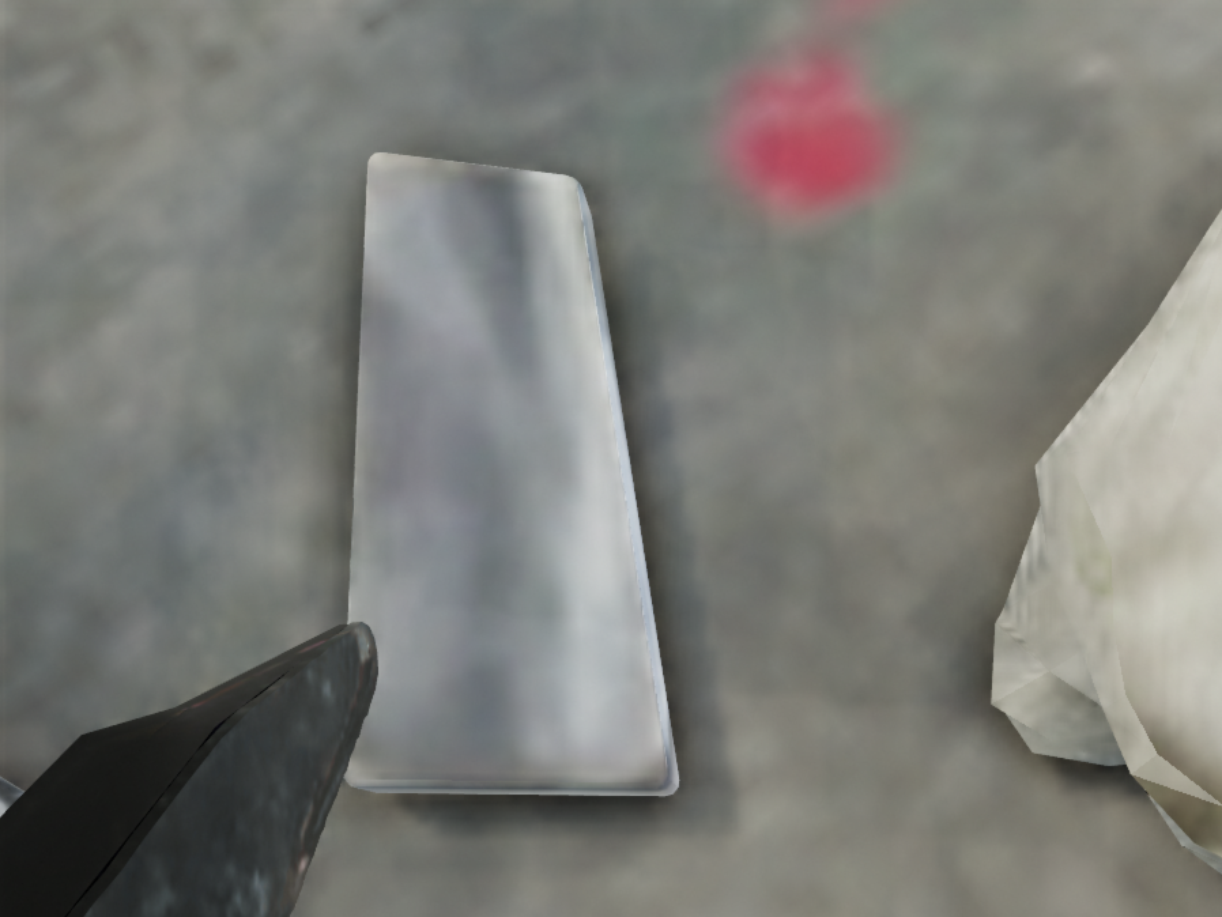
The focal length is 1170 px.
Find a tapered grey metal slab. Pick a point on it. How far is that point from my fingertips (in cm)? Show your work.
Where the fingertips would meet: at (820, 576), depth ≈ 13.7 cm
Tapered grey metal slab: at (493, 286), depth ≈ 23.3 cm
Ahead = object depth - fingertip depth = 23.3 - 13.7 = 9.6 cm
Right of the fingertips ≈ -5.4 cm
Down from the fingertips ≈ -5.3 cm
Distance = √(ahead² + right² + down²) = √(9.6² + (-5.4)² + (-5.3)²) = 12.2 cm
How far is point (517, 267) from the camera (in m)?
0.233
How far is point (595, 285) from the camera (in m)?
0.232
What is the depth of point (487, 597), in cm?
21.3
